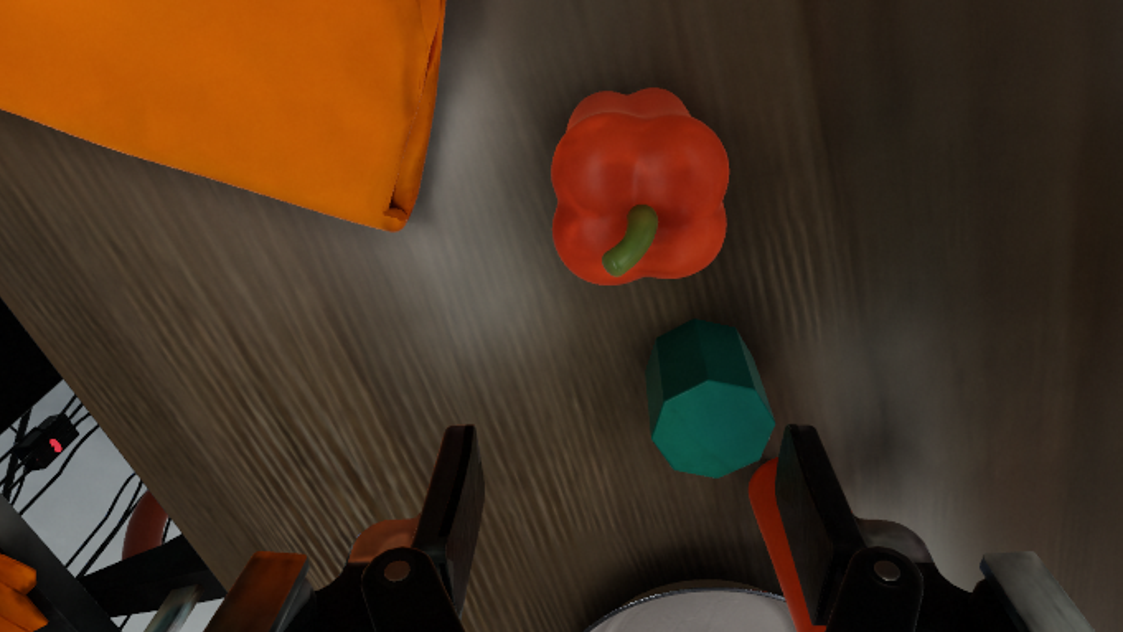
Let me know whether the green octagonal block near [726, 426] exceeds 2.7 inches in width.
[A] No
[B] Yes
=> A
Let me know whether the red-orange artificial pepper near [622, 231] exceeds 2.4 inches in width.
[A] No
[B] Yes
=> A
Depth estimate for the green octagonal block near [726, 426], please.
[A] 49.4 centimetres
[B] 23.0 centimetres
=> B
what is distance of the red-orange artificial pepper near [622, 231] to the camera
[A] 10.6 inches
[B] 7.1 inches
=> B
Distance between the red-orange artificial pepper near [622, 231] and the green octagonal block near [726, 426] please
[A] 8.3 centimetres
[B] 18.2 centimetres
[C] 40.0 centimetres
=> A
